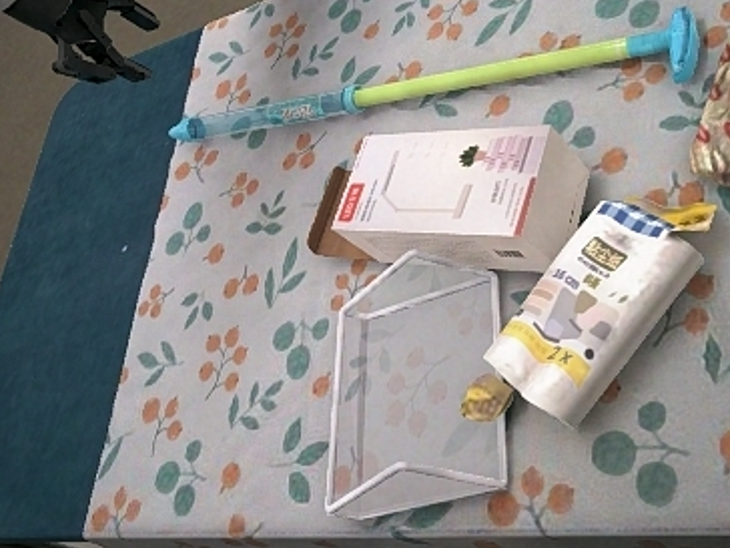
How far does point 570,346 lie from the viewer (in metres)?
0.701

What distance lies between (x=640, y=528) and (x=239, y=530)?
15.25 inches

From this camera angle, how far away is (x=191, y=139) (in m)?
1.167

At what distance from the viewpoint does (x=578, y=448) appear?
72.0 centimetres

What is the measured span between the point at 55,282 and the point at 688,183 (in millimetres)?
846

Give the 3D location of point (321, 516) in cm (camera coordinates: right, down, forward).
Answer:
(-3.9, 21.7, 83.5)

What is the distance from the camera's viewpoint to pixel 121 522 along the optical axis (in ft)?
3.219

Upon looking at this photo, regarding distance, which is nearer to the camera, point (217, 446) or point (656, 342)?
point (656, 342)

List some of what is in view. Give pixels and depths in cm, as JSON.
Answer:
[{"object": "white mesh basket", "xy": [382, 378], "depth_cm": 85.6}]

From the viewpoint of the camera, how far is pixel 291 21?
1189mm

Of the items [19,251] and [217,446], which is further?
[19,251]

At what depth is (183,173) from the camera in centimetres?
118.5

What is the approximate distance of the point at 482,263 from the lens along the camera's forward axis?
827 mm

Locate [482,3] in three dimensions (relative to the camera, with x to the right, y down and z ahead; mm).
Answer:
(126, -291, 996)

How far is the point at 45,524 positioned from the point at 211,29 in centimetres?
68.4

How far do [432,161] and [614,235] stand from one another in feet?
0.594

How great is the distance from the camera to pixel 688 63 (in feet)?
2.588

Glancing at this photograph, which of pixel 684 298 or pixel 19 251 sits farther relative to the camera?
pixel 19 251
